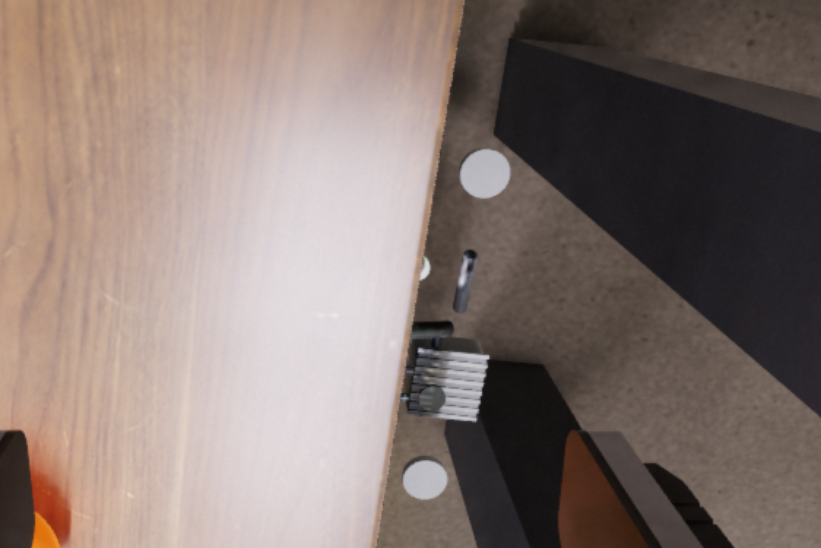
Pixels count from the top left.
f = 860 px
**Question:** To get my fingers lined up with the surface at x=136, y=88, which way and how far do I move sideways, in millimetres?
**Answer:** left: 74mm

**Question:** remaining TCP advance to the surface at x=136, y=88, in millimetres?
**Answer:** 275mm

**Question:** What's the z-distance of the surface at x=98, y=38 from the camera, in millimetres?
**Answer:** 391mm

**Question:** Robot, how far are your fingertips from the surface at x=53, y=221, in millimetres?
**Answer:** 302mm

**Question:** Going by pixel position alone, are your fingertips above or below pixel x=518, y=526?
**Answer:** above

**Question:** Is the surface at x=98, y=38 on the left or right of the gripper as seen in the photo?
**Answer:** left

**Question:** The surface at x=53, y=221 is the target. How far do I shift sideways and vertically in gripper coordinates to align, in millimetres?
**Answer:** left: 118mm / down: 35mm

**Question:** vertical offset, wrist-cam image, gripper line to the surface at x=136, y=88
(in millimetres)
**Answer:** up: 29mm

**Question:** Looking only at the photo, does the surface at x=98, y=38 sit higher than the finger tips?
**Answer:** yes

